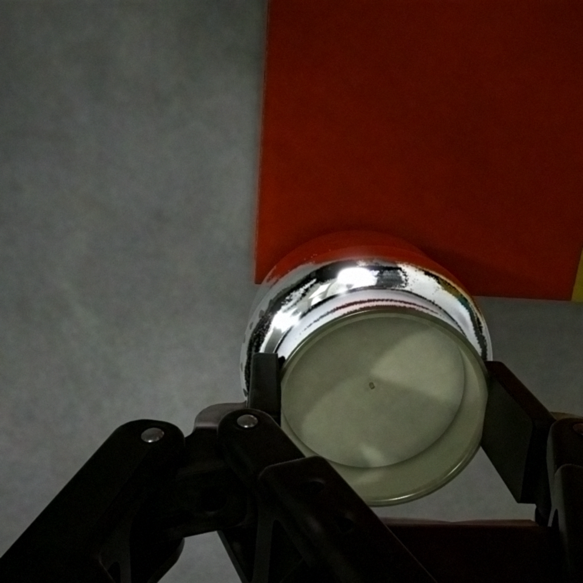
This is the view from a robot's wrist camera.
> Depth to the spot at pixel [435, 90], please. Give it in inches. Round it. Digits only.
8
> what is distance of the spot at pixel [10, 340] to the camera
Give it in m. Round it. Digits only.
0.28
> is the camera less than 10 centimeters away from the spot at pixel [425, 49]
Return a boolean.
false
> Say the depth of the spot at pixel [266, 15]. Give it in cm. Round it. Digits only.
24
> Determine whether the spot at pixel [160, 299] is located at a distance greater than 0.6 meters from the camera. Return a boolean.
false
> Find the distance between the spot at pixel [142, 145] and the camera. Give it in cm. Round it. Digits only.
25
